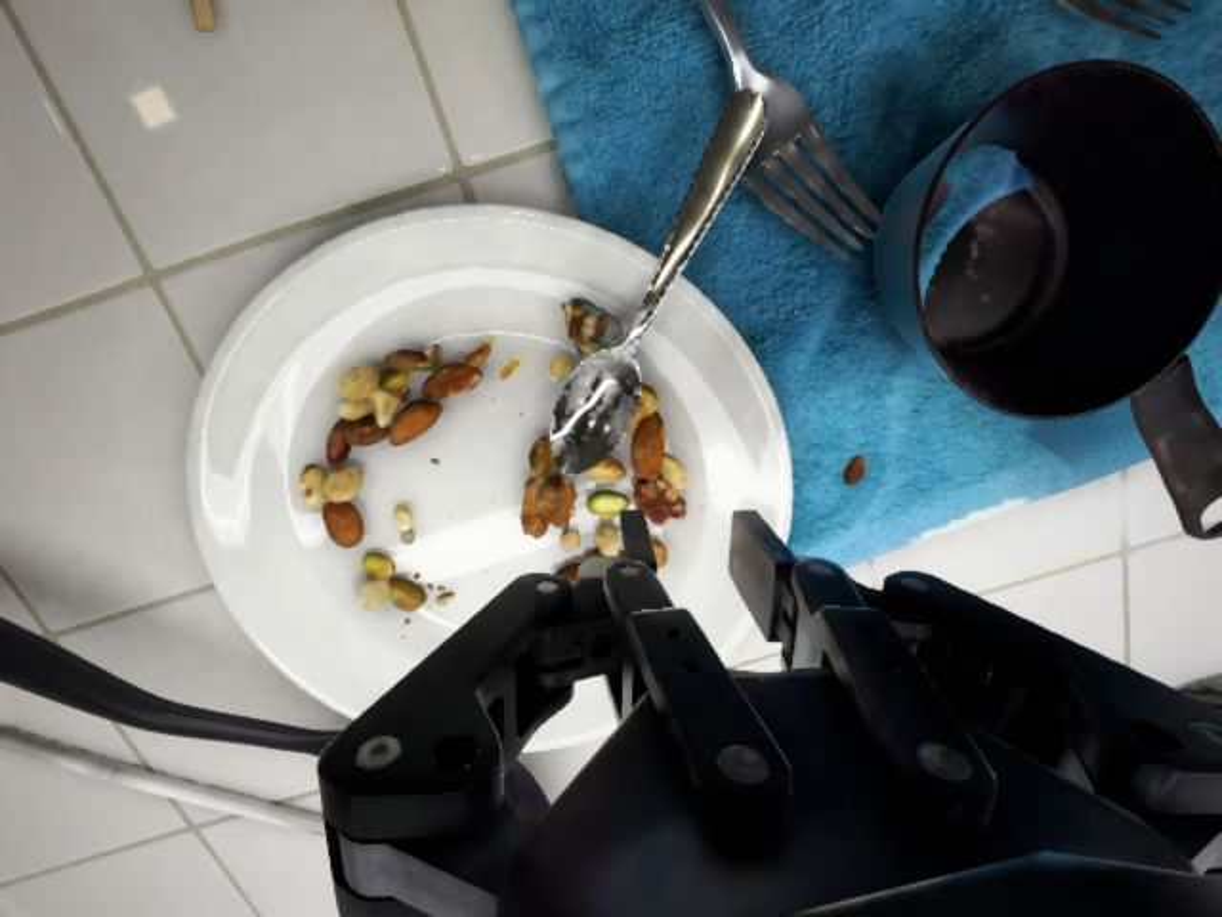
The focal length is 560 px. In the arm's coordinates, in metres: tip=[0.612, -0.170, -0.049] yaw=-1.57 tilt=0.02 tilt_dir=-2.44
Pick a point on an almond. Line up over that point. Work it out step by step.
Almond: pixel (417, 419)
Where the gripper would land: (665, 493)
Gap right in the picture ≈ -0.090 m
Gap up in the picture ≈ 0.027 m
Picture right, in the arm's axes = (cos(yaw), sin(yaw)) = (cos(-1.57), sin(-1.57)) = (0.001, -1.000)
Picture up, in the arm's axes = (-sin(yaw), cos(yaw)) = (1.000, 0.001)
Move = gap right × picture right + gap up × picture up = -0.090 × (0.001, -1.000) + 0.027 × (1.000, 0.001) = (0.027, 0.090) m
Goal = tip + move = (0.612, -0.170) + (0.027, 0.090) = (0.639, -0.080) m
Distance to move = √(0.027² + 0.090²) = 0.094 m
Lined up to begin with (within 0.02 m)? 0.094 ≥ 0.02, so no
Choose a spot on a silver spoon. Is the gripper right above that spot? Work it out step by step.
Silver spoon: pixel (604, 381)
Where the gripper would land: (665, 493)
Gap right in the picture ≈ -0.024 m
Gap up in the picture ≈ 0.041 m
Picture right, in the arm's axes = (cos(yaw), sin(yaw)) = (cos(-1.57), sin(-1.57)) = (0.001, -1.000)
Picture up, in the arm's axes = (-sin(yaw), cos(yaw)) = (1.000, 0.001)
Move = gap right × picture right + gap up × picture up = -0.024 × (0.001, -1.000) + 0.041 × (1.000, 0.001) = (0.041, 0.024) m
Goal = tip + move = (0.612, -0.170) + (0.041, 0.024) = (0.653, -0.146) m
Distance to move = √(0.041² + 0.024²) = 0.048 m
Lined up (within 0.02 m)? 0.048 ≥ 0.02, so no
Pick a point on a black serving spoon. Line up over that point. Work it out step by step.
Black serving spoon: pixel (104, 698)
Where the gripper would land: (665, 493)
Gap right in the picture ≈ -0.202 m
Gap up in the picture ≈ -0.070 m
Picture right, in the arm's axes = (cos(yaw), sin(yaw)) = (cos(-1.57), sin(-1.57)) = (0.001, -1.000)
Picture up, in the arm's axes = (-sin(yaw), cos(yaw)) = (1.000, 0.001)
Move = gap right × picture right + gap up × picture up = -0.202 × (0.001, -1.000) + (-0.070) × (1.000, 0.001) = (-0.070, 0.202) m
Goal = tip + move = (0.612, -0.170) + (-0.070, 0.202) = (0.542, 0.032) m
Distance to move = √((-0.070)² + 0.202²) = 0.214 m
Lined up to begin with (within 0.02 m)? 0.214 ≥ 0.02, so no
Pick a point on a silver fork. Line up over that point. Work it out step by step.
Silver fork: pixel (789, 119)
Where the gripper would land: (665, 493)
Gap right in the picture ≈ 0.035 m
Gap up in the picture ≈ 0.127 m
Picture right, in the arm's axes = (cos(yaw), sin(yaw)) = (cos(-1.57), sin(-1.57)) = (0.001, -1.000)
Picture up, in the arm's axes = (-sin(yaw), cos(yaw)) = (1.000, 0.001)
Move = gap right × picture right + gap up × picture up = 0.035 × (0.001, -1.000) + 0.127 × (1.000, 0.001) = (0.127, -0.035) m
Goal = tip + move = (0.612, -0.170) + (0.127, -0.035) = (0.739, -0.205) m
Distance to move = √(0.127² + (-0.035)²) = 0.132 m
Lined up to begin with (within 0.02 m)? 0.132 ≥ 0.02, so no
